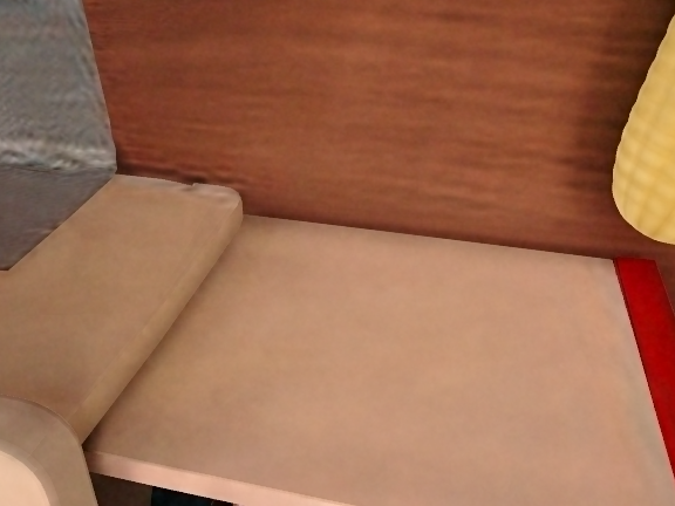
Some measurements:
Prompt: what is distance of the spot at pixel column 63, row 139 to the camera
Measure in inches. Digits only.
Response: 7.0

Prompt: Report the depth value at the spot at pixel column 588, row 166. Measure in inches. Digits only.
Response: 5.9

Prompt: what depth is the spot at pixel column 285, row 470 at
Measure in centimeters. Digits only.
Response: 10.1

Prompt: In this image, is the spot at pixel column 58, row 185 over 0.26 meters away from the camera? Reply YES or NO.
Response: NO

